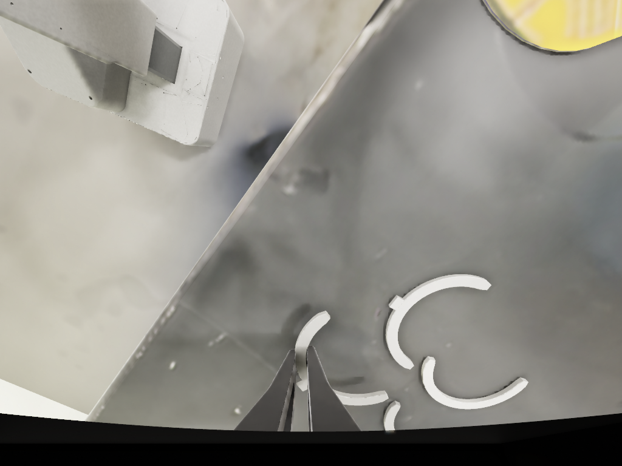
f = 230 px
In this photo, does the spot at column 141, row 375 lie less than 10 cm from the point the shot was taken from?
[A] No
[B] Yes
[A]
